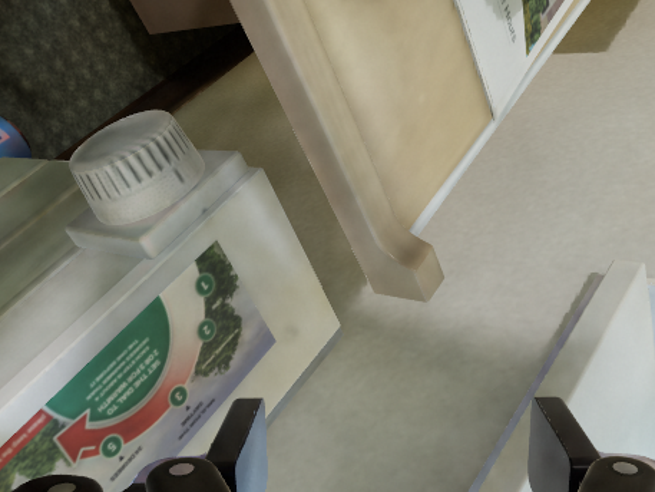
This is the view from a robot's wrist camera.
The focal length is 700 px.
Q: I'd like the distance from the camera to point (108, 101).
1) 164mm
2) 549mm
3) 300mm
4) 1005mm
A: 4
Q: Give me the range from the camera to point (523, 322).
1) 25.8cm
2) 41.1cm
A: 2
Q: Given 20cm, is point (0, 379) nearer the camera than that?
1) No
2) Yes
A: 1
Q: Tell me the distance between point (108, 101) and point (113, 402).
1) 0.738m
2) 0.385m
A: 1
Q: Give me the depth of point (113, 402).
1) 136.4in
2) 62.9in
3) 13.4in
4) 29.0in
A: 3
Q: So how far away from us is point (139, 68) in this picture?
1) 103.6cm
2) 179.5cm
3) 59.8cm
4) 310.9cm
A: 1
